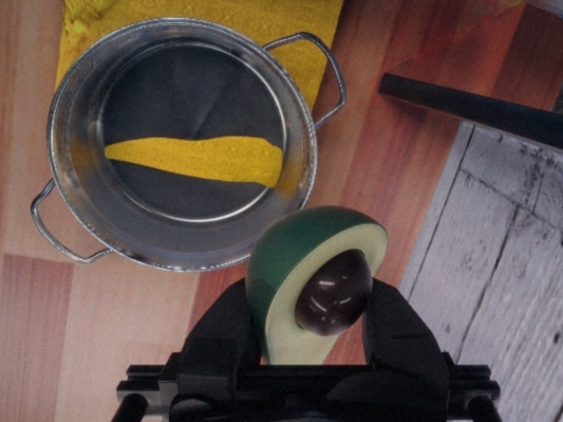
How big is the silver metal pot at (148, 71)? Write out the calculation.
True span ≈ 9.8 cm
Edge pixels: (46, 129), (316, 162)
Span in pixels = √((316 − 46)² + (162 − 129)²) = 272 px
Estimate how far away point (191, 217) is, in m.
0.218
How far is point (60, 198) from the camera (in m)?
0.211
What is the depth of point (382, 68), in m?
0.216
